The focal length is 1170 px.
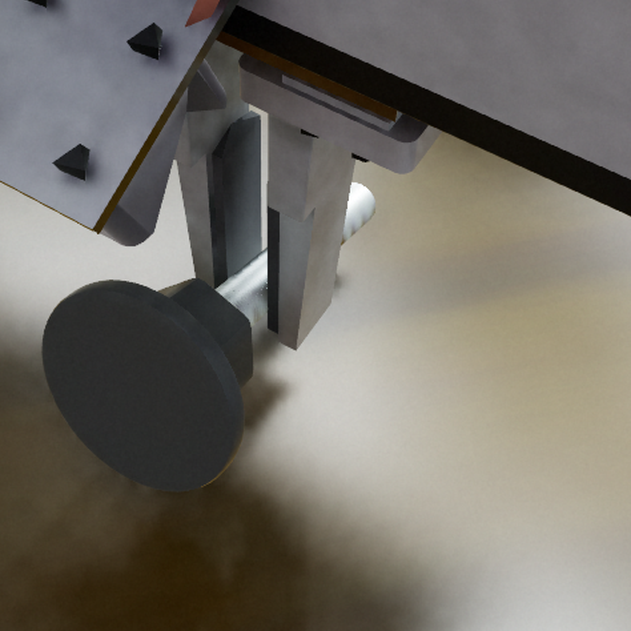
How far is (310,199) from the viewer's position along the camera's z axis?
0.603ft

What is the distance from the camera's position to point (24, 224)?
0.271 m

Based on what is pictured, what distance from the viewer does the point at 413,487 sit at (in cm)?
23.5

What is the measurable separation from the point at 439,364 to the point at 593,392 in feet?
0.111

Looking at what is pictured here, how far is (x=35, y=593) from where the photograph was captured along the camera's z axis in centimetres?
21.2

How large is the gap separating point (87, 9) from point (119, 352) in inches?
2.88

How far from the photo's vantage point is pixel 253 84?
154 mm

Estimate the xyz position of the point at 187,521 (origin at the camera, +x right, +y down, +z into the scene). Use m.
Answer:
(-0.025, 0.039, 0.225)

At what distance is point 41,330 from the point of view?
0.825 ft

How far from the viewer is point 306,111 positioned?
15.2cm

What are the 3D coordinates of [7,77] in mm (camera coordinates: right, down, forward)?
(-36, -27, 133)

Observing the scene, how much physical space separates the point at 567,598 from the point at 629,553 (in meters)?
0.017

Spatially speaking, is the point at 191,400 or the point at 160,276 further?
the point at 160,276

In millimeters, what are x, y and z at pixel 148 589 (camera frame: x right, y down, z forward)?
(-31, 50, 215)

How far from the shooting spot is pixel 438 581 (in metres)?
0.222

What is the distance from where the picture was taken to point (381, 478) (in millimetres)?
236

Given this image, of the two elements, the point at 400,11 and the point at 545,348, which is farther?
the point at 545,348

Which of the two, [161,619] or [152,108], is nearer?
[152,108]

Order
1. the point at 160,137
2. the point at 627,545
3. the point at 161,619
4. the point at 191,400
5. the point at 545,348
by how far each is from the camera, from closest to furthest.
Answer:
1. the point at 160,137
2. the point at 191,400
3. the point at 161,619
4. the point at 627,545
5. the point at 545,348

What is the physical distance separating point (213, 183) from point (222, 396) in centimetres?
3.9

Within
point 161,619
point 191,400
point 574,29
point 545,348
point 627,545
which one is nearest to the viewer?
point 574,29

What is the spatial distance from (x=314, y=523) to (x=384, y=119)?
0.342 ft
